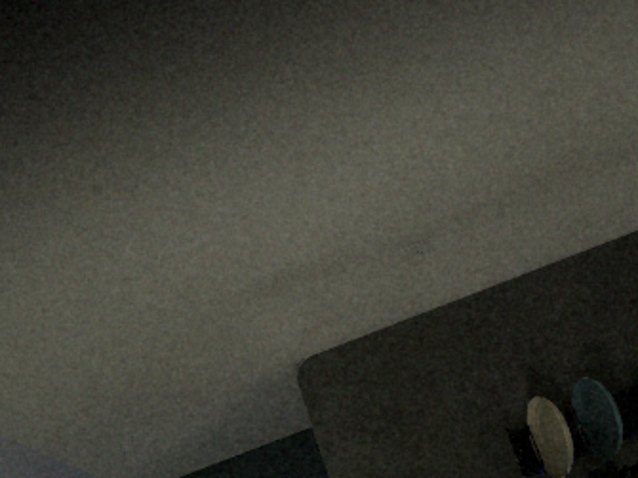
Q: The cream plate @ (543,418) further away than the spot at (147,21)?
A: yes
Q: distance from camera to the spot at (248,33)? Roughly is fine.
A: 2.1 m
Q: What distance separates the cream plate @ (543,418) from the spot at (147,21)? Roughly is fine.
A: 1.8 m
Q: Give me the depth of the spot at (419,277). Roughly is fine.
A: 3.4 m
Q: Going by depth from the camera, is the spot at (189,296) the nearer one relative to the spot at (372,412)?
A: yes
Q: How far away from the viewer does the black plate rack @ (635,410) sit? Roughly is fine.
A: 3.5 m
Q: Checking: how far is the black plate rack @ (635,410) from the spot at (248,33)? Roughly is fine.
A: 1.8 m
